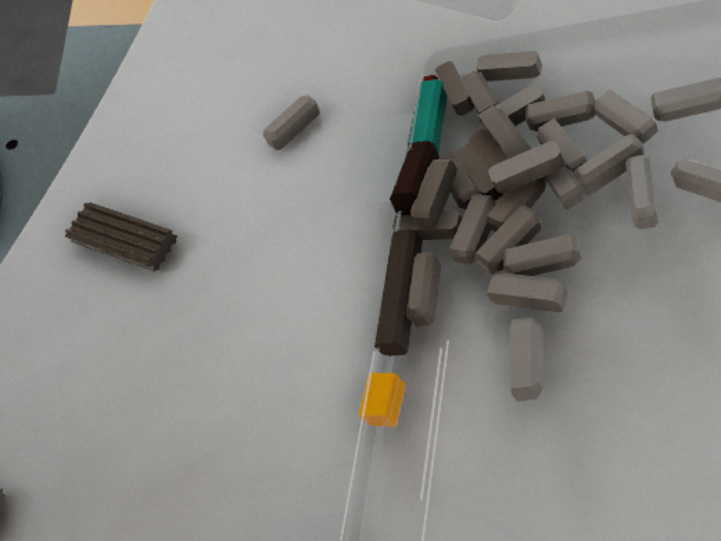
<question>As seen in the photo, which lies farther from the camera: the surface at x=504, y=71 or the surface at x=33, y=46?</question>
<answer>The surface at x=504, y=71.</answer>
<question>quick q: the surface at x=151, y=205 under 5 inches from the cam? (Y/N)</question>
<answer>N.</answer>
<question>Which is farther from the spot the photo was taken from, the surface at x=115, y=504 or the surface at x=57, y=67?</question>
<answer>The surface at x=115, y=504.</answer>
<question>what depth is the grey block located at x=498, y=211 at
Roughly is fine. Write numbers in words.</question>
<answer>Nine inches.</answer>
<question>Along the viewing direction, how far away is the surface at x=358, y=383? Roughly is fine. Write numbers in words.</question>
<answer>Ten inches.</answer>
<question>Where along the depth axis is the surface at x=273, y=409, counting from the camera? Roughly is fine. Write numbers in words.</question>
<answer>Ten inches.</answer>
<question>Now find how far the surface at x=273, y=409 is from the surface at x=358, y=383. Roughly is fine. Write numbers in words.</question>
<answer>One inch.</answer>
